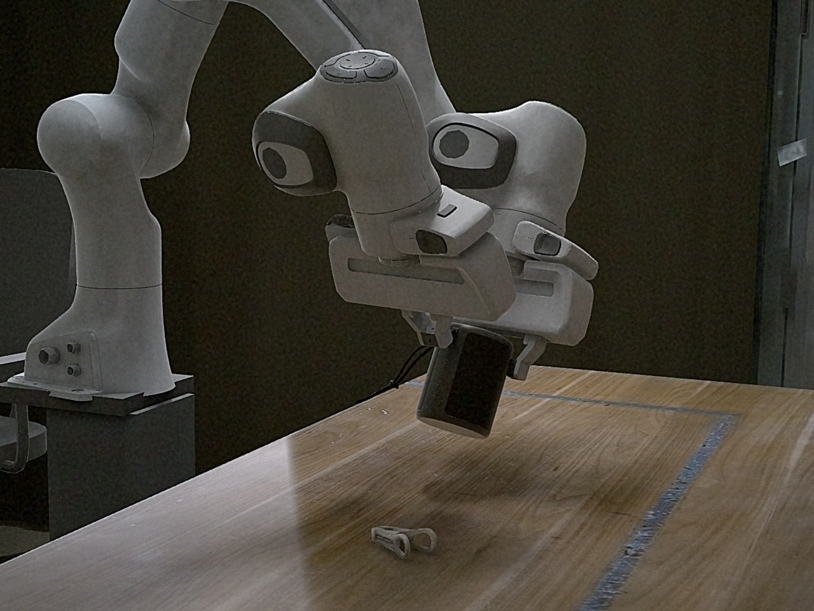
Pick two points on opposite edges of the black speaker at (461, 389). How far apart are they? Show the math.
Real size ≈ 11.5 cm
Edges: (450, 432), (479, 327)
Size in pixels = √((479 - 450)² + (432 - 327)²) = 109 px
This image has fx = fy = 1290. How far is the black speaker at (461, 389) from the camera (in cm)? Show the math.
Distance = focal length × real size / size in pixels = 1290 × 11.5 / 109 = 136.1 cm
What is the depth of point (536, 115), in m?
1.368
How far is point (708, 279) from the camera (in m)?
3.087
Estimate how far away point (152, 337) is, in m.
1.691
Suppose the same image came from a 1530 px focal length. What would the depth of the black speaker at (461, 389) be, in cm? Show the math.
Distance = focal length × real size / size in pixels = 1530 × 11.5 / 109 = 161.4 cm
